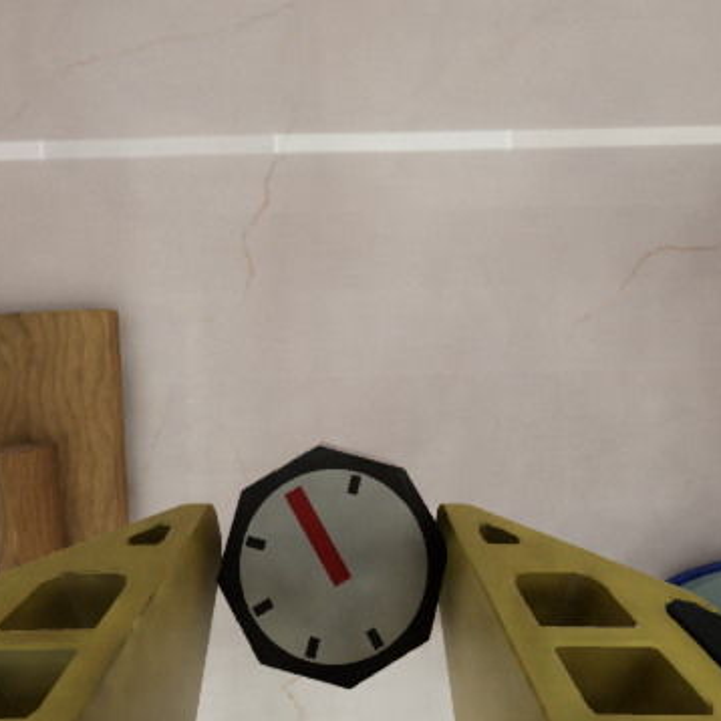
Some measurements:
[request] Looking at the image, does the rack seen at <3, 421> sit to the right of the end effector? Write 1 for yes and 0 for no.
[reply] 0
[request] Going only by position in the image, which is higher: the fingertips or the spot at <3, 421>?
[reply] the spot at <3, 421>
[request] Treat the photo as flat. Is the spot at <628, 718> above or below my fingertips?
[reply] below
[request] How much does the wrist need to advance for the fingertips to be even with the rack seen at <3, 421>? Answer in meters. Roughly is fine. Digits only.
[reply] 0.14
